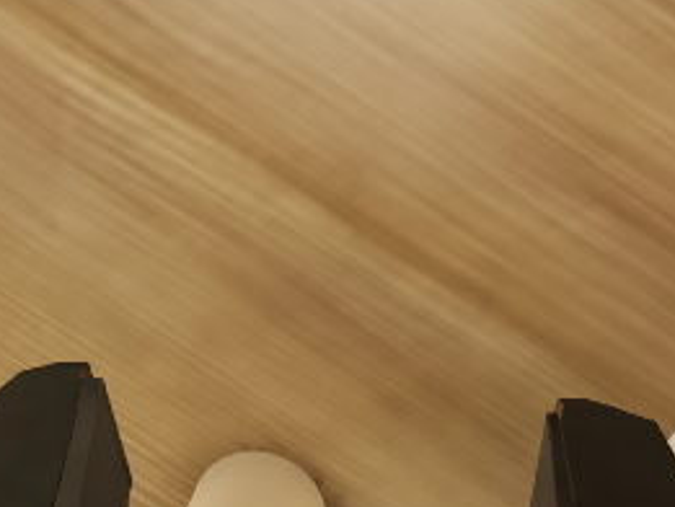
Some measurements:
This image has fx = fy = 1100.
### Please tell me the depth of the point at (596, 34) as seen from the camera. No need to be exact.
19 cm.

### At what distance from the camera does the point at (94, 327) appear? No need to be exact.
22 cm.

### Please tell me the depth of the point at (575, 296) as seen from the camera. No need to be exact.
21 cm.

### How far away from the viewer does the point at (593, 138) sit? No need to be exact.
20 cm.

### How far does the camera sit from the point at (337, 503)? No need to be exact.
23 cm.

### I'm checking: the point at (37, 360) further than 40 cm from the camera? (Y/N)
N.

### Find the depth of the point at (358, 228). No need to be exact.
21 cm.

